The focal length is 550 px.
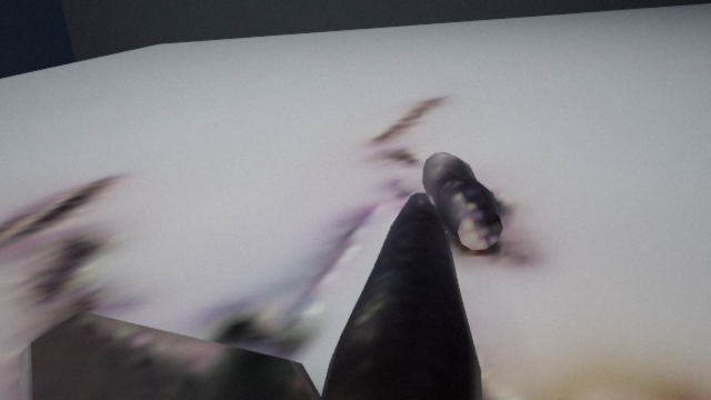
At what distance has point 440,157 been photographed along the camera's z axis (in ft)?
0.957

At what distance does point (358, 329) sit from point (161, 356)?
58 mm

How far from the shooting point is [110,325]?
17.3cm

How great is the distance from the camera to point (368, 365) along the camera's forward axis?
0.429 ft

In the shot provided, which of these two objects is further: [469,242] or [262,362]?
[469,242]

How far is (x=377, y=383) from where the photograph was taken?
0.124 meters

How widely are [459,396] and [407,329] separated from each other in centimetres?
2.2

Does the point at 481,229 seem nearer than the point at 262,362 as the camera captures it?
No

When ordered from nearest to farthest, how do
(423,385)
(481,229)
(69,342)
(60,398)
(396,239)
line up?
(423,385)
(60,398)
(69,342)
(396,239)
(481,229)

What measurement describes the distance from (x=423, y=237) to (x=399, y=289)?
0.135 ft

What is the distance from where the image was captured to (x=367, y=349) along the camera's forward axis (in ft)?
0.448

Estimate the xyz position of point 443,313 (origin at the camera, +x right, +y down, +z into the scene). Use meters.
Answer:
(0.024, 0.031, 0.152)

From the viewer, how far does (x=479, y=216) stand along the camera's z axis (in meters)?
0.236

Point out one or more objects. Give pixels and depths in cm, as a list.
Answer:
- small dark cylinder (479,226): 23.8 cm

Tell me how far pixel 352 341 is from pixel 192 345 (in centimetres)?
5.0

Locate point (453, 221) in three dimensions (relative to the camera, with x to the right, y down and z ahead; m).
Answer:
(0.043, 0.010, 0.242)

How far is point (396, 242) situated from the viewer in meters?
0.198

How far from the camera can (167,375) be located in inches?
5.89
